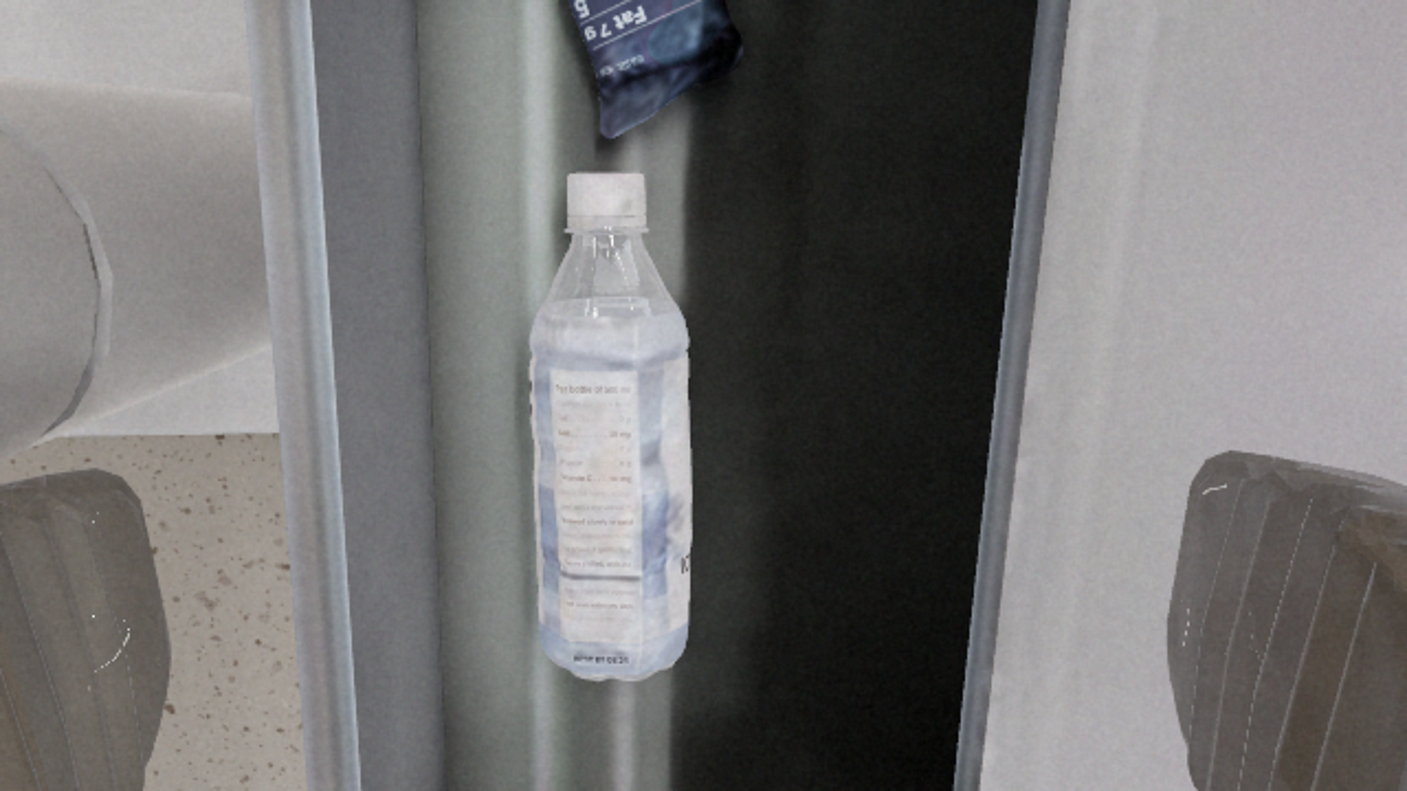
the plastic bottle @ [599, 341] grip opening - 0.061 metres
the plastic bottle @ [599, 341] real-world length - 0.176 metres
